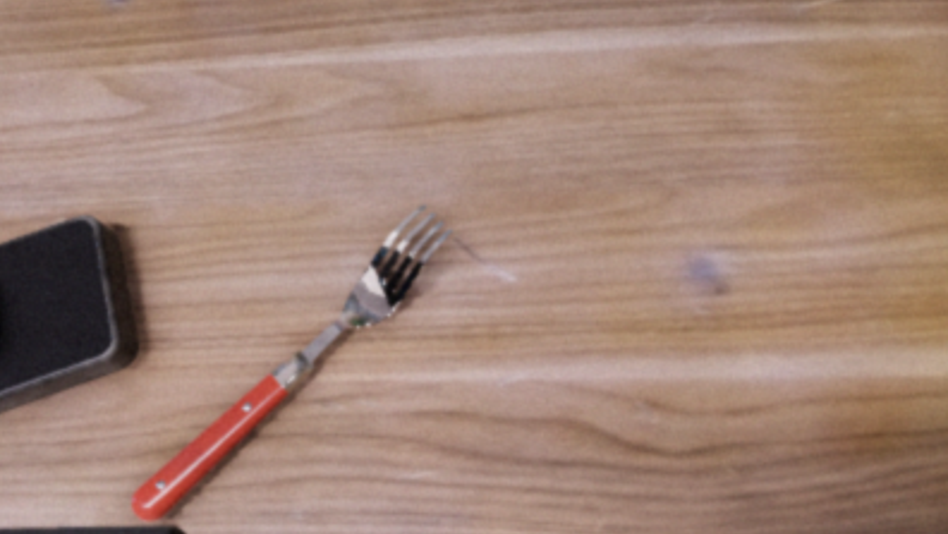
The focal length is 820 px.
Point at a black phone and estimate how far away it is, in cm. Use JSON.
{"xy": [51, 281], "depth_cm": 39.8}
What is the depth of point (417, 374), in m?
0.39
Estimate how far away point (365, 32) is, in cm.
44.8
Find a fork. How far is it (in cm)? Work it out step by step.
Location: (156, 494)
Opposite edges: (145, 521), (442, 221)
Span in pixels = sqrt((442 - 145)**2 + (521 - 221)**2) = 422 px
Real span ~ 18.9 cm
Distance = focal length * real span / span in pixels = 820 * 18.9 / 422 = 36.7 cm
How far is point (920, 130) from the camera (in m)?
0.40
